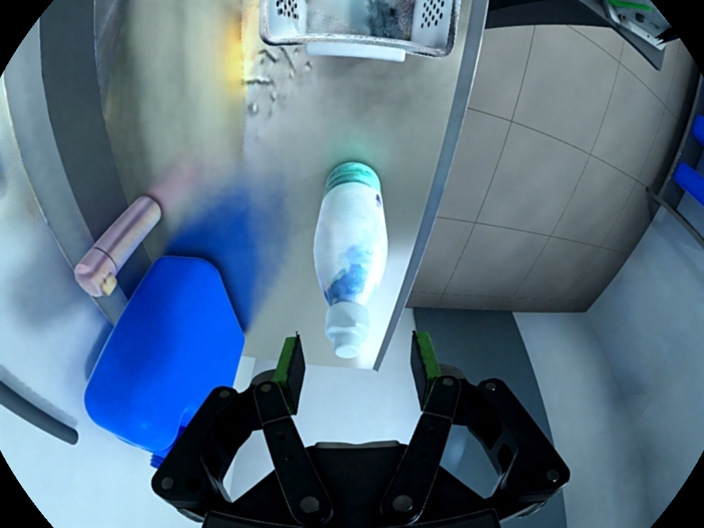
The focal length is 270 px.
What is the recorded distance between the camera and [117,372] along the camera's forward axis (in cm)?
28.0

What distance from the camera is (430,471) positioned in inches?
2.48

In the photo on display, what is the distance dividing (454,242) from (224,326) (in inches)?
55.19

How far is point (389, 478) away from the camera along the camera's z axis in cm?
6.7

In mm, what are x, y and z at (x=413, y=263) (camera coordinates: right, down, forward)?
(111, -1, 488)

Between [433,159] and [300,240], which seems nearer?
[433,159]

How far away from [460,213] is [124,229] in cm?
149.5

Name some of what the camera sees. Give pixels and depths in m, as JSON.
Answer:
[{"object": "pink thermos", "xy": [132, 231], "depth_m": 0.342}, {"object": "white bottle", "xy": [361, 219], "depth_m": 0.256}, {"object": "blue container", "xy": [134, 400], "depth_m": 0.260}]

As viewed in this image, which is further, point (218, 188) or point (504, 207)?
point (504, 207)

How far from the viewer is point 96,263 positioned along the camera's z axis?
0.27 metres

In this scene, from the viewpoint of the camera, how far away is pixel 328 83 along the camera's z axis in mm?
291

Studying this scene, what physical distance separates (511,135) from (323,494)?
1.50 meters

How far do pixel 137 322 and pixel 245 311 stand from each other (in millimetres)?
277

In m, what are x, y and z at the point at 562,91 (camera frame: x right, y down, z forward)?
(1.057, -0.864, 0.894)

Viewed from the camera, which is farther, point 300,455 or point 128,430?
point 128,430

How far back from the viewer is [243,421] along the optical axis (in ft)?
0.33

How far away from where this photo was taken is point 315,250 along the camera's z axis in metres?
0.26

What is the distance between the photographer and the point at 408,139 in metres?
0.34
